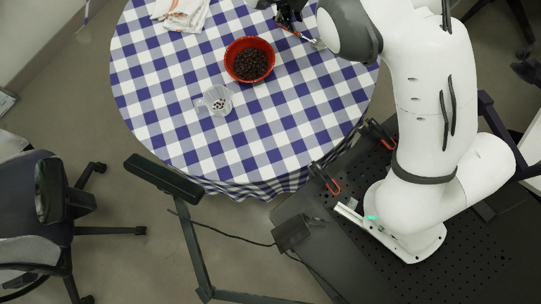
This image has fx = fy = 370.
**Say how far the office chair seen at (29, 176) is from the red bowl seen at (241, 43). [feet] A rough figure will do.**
3

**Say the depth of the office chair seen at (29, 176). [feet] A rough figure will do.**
5

